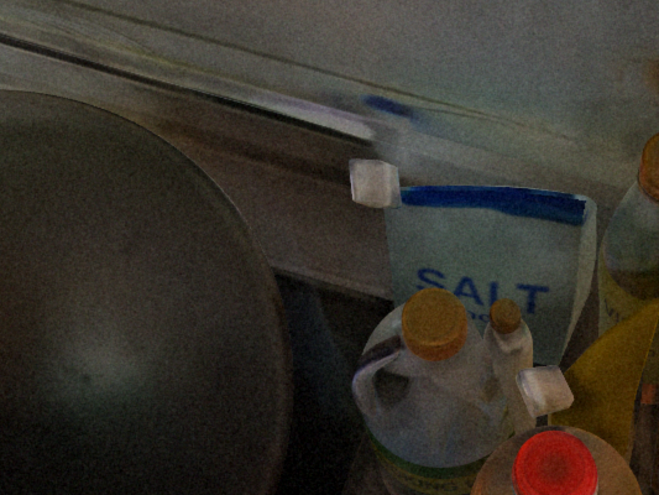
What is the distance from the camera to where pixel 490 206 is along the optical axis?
0.951 metres

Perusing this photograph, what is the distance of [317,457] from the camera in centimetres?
106.7

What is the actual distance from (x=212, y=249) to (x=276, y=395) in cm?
8.0

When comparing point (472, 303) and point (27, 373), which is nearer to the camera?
point (27, 373)

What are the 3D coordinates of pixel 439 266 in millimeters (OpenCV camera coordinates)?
(57, 10, 1014)

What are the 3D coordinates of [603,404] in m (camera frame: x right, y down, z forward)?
(0.124, 0.071, 0.891)

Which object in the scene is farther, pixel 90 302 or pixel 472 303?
pixel 472 303

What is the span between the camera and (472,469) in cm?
94.6

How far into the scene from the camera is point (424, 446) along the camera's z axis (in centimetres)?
92.1

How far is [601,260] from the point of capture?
94.3 centimetres

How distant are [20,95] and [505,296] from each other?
26.9cm

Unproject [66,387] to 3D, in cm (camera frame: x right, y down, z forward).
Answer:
(-12.0, 6.4, 89.8)

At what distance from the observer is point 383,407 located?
918 mm

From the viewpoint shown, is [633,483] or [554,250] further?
[554,250]

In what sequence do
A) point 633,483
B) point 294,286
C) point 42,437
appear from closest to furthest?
point 633,483
point 42,437
point 294,286

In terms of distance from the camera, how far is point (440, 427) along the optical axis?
908 mm

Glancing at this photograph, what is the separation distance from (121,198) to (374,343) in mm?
143

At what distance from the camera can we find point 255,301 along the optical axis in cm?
94.1

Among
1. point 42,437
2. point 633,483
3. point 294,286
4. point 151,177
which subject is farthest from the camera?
point 294,286

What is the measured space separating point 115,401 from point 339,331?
8.71 inches

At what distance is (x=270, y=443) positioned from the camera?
91.3 cm

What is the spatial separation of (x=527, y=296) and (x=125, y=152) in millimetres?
218

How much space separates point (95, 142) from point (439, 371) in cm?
21.8
